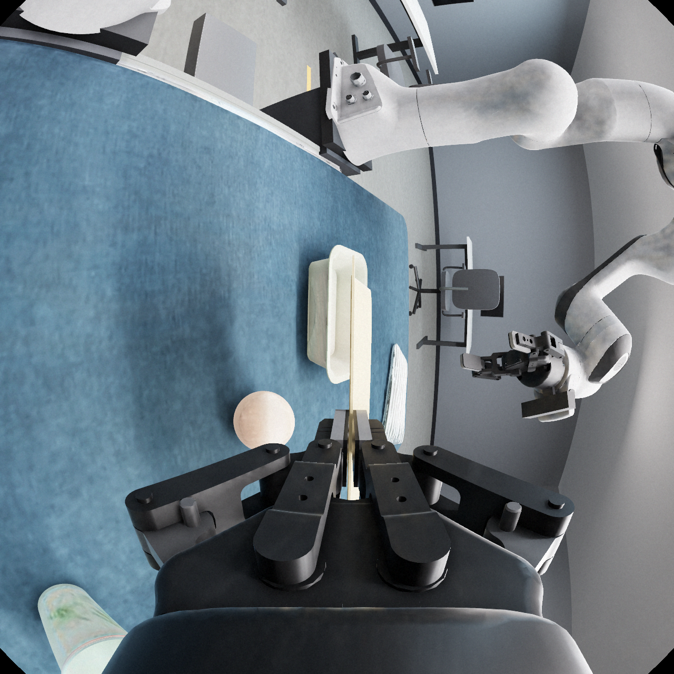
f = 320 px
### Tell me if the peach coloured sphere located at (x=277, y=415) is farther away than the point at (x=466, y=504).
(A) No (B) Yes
B

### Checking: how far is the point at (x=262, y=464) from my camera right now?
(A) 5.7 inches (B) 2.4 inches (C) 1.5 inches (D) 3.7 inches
D

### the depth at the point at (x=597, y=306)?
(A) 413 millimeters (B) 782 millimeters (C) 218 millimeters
A

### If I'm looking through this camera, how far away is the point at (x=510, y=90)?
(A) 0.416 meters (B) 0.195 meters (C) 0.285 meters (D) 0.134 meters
C

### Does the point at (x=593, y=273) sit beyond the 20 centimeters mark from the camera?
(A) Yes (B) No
A

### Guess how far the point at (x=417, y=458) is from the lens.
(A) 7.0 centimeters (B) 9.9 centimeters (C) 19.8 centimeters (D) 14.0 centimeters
B

